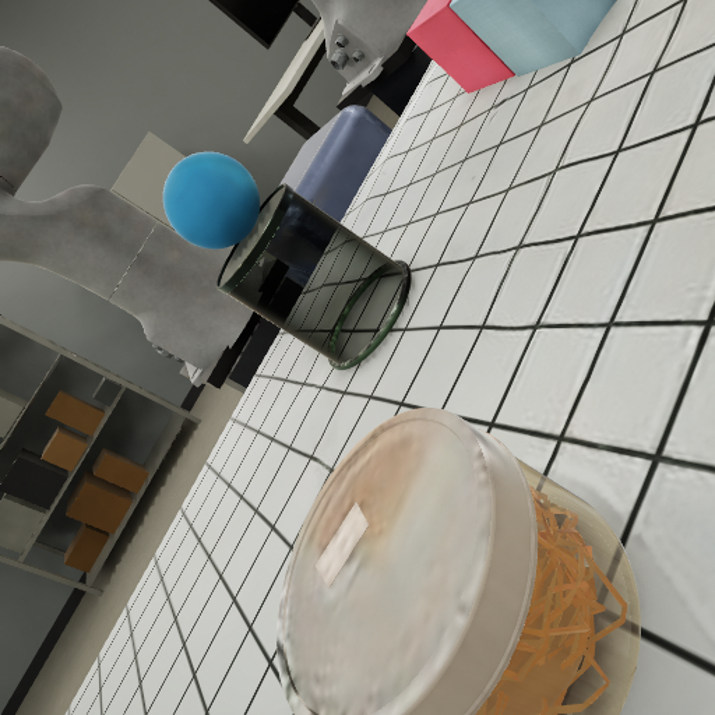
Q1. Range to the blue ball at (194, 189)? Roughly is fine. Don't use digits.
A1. thirty-five centimetres

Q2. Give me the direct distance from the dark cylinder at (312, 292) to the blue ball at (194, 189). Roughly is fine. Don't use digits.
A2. ten centimetres

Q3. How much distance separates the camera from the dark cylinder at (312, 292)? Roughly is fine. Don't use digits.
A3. thirty-five centimetres

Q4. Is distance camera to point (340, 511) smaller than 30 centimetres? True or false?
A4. true

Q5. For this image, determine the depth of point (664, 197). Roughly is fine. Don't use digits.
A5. twenty-three centimetres

